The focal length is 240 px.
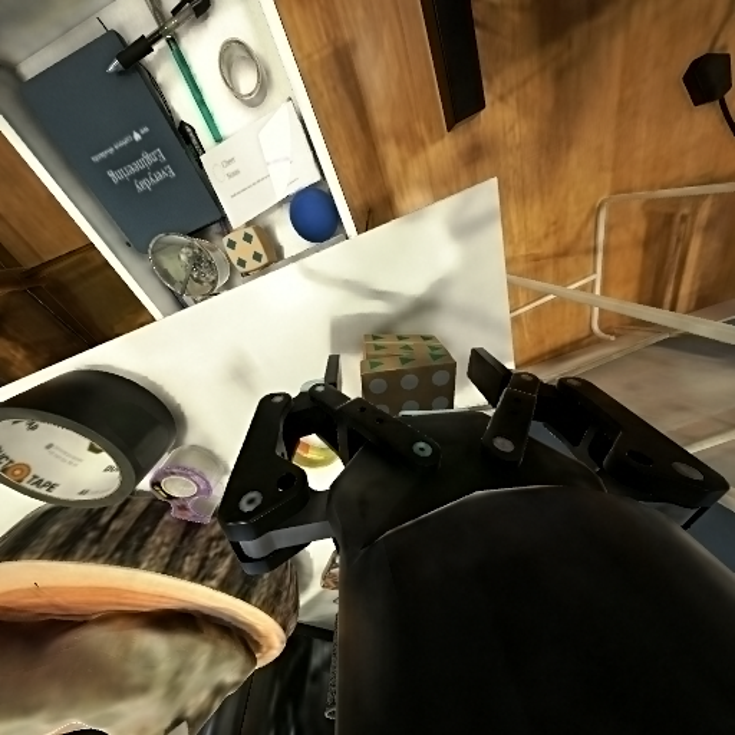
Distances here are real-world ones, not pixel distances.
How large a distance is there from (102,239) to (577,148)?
1.18m

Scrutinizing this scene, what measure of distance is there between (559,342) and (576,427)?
118.4 cm

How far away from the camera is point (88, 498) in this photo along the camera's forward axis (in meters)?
0.19

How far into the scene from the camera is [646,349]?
819 millimetres

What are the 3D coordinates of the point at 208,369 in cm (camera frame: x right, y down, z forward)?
(-12.6, 0.2, 19.3)

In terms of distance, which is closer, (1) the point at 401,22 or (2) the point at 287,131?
(2) the point at 287,131

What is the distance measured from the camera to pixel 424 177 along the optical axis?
0.75 metres

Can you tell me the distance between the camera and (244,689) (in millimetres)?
345

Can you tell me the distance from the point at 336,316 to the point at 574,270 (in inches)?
44.45

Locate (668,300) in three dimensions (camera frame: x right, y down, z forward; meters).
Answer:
(1.219, -0.271, 0.985)

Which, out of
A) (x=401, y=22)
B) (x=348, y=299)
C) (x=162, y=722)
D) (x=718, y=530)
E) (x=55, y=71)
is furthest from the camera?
(x=401, y=22)

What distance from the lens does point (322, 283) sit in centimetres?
16.8

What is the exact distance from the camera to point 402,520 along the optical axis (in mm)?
61

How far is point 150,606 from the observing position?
0.753 feet

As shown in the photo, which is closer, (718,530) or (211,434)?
(211,434)

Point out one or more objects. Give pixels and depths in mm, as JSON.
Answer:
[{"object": "tape dispenser", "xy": [198, 488], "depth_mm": 223}, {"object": "tape roll", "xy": [226, 61], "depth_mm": 276}, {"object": "black gel pen", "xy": [131, 52], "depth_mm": 256}, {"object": "clear round container", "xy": [171, 267], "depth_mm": 350}, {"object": "dark blue book", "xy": [111, 112], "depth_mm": 280}, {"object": "white stationery", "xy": [234, 188], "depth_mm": 319}]

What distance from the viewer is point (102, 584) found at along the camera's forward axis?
0.21 metres

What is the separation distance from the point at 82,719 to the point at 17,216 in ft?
4.07
